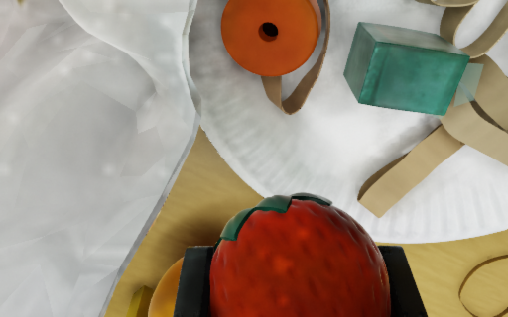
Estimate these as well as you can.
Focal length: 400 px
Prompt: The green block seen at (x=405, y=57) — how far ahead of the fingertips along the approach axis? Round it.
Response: 7 cm

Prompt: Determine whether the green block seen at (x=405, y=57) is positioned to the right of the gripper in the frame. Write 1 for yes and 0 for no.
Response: 1

